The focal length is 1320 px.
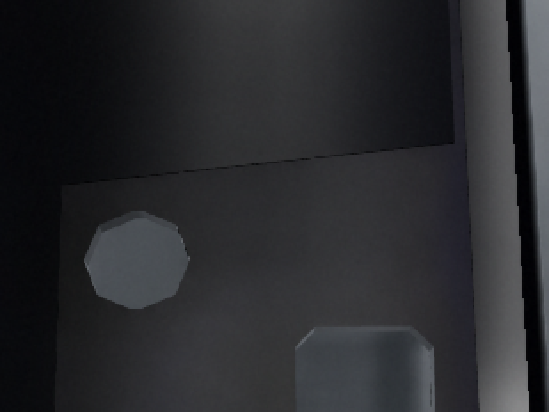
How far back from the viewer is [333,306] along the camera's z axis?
0.306 ft

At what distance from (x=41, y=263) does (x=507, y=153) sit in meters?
0.034

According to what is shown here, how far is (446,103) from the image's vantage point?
3.81 inches

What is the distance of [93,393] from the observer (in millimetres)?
91

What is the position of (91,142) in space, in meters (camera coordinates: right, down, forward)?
(-0.013, -0.005, 0.096)

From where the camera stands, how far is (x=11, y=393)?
91 millimetres

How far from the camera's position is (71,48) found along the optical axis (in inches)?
3.85

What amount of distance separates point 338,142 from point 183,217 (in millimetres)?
12

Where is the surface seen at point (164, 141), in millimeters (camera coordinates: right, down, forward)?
(-8, -5, 96)

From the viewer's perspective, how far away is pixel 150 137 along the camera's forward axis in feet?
0.315

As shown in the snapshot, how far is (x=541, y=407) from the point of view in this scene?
0.093 meters

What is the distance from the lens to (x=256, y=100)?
0.318 ft

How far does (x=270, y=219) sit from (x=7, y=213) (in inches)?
0.75

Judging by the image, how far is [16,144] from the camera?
9.6cm

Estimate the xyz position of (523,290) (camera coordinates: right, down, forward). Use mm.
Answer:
(18, 6, 95)

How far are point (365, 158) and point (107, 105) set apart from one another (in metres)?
0.019
